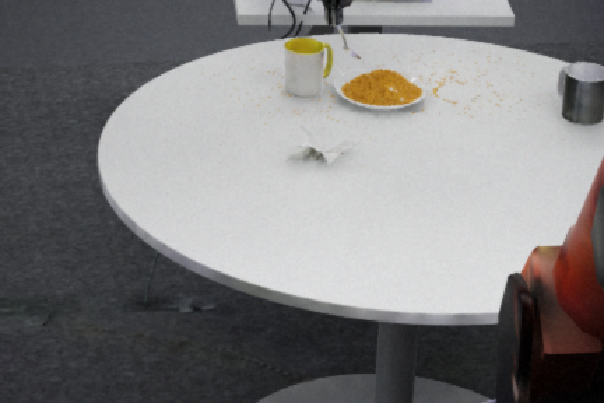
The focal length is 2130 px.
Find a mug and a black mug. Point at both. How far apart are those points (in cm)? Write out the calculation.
Mug: at (299, 81), depth ≈ 426.7 cm
Black mug: at (582, 87), depth ≈ 420.4 cm
Gap in the image plane ≈ 56.0 cm
Depth gap = 426.7 − 420.4 = 6.3 cm
Straight-line distance = √(gap in the image plane² + depth gap²) = √(56.0² + 6.3²) = 56.4 cm
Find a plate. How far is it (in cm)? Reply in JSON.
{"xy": [358, 72], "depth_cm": 437.6}
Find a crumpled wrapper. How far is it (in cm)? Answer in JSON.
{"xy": [312, 143], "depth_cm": 400.5}
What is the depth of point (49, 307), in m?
4.894
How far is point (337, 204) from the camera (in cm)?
388.1
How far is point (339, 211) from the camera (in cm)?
385.7
